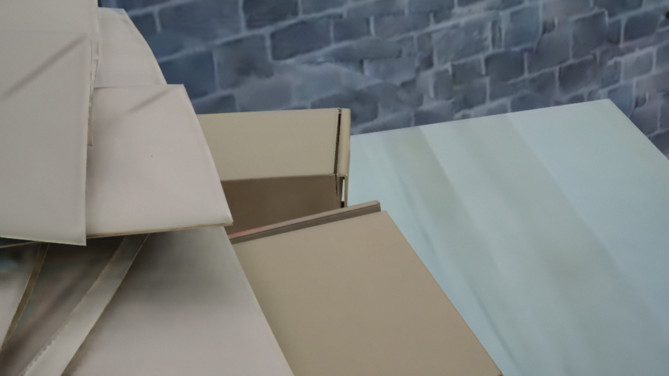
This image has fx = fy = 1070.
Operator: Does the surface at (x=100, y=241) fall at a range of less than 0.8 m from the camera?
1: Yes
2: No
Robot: 1: Yes
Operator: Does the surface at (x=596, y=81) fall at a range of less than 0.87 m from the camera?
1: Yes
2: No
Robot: 2: No
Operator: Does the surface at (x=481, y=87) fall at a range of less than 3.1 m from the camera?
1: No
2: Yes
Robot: 2: Yes
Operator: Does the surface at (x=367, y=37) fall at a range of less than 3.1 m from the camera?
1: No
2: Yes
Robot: 2: Yes
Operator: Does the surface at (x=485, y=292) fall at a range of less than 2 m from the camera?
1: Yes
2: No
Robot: 1: Yes
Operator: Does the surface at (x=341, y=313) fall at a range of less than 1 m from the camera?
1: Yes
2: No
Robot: 1: Yes
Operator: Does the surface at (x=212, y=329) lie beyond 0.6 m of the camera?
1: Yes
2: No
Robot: 2: No
